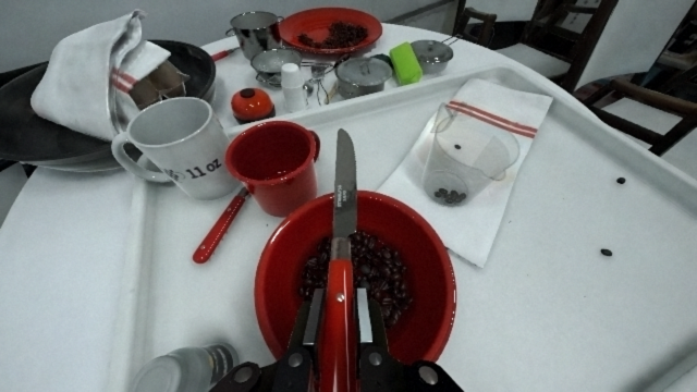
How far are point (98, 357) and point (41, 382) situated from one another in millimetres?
41

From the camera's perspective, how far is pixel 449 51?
0.463m

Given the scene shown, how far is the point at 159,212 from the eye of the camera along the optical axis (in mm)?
273

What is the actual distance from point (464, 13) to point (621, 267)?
1313 millimetres

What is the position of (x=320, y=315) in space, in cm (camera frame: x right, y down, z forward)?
(-1.3, 5.7, 10.7)

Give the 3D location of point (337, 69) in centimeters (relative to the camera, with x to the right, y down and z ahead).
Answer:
(-2.1, -23.4, 41.2)

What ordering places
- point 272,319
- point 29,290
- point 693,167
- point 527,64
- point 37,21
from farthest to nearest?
point 527,64
point 693,167
point 37,21
point 29,290
point 272,319

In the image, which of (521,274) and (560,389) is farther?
(521,274)

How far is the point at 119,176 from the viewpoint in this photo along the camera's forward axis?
31.6 centimetres

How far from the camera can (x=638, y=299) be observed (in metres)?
0.224

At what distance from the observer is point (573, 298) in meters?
0.225

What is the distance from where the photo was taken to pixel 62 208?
0.287 m

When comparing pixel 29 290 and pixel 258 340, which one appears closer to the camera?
pixel 258 340

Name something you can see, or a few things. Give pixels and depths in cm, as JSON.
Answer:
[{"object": "white mug", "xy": [169, 131], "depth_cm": 26.7}, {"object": "red handled utensil", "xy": [343, 224], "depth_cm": 15.1}, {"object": "red mug", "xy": [294, 154], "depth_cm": 28.9}, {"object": "clear plastic container", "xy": [462, 167], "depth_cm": 21.0}, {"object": "white towel", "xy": [88, 88], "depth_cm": 32.3}, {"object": "steel saucepan", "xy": [253, 39], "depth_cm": 44.8}]

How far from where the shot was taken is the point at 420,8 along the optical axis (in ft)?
3.654

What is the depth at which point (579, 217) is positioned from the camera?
0.908 ft

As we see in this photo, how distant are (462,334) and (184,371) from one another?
0.220 meters

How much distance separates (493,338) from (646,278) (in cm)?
18.9
